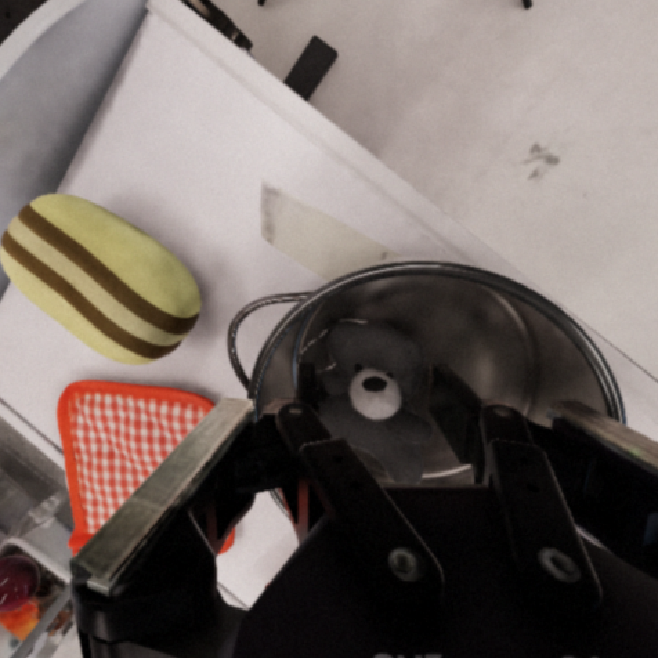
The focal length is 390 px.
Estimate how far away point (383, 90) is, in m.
0.90
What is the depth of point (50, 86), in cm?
16.9
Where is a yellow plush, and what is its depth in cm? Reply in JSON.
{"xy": [104, 260], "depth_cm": 15.6}
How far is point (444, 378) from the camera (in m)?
0.15
